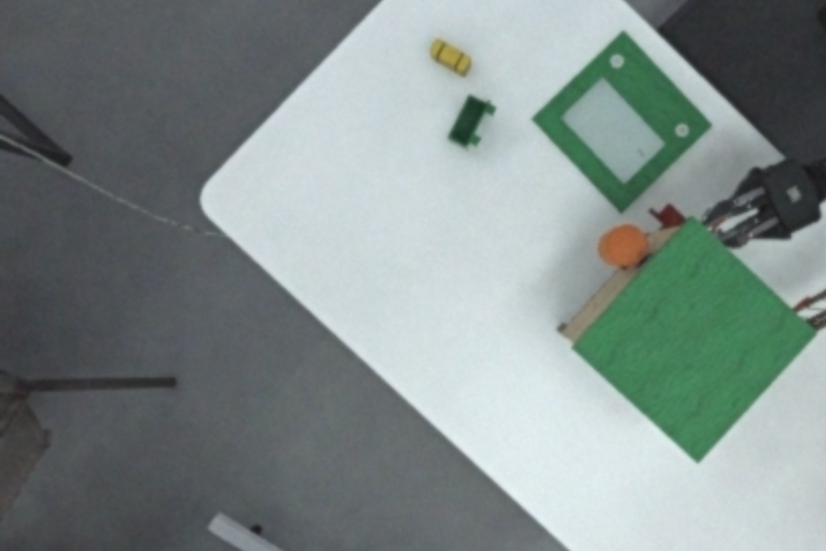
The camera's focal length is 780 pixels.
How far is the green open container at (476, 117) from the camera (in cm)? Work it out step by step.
Real span: about 6.9 cm
Opposite edges: (460, 146), (483, 100)
Span in the image = sqrt((483 - 460)^2 + (146 - 100)^2) = 51 px
Distance = focal length * real span / span in the image = 780 * 6.9 / 51 = 105.5 cm
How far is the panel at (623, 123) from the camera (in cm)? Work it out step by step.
Real span: about 17.6 cm
Opposite edges: (577, 74), (667, 169)
Span in the image = sqrt((667 - 577)^2 + (169 - 74)^2) = 131 px
Distance = focal length * real span / span in the image = 780 * 17.6 / 131 = 104.8 cm
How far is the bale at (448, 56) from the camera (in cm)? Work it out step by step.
Real span: about 5.4 cm
Opposite edges: (431, 46), (468, 68)
Span in the image = sqrt((468 - 431)^2 + (68 - 46)^2) = 43 px
Distance = focal length * real span / span in the image = 780 * 5.4 / 43 = 98.0 cm
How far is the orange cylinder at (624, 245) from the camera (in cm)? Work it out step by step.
Real span: about 5.6 cm
Opposite edges: (599, 254), (646, 238)
Span in the image = sqrt((646 - 599)^2 + (254 - 238)^2) = 50 px
Distance = focal length * real span / span in the image = 780 * 5.6 / 50 = 87.4 cm
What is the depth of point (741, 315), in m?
0.838
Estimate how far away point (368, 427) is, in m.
1.810
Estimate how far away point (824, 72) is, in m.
1.650
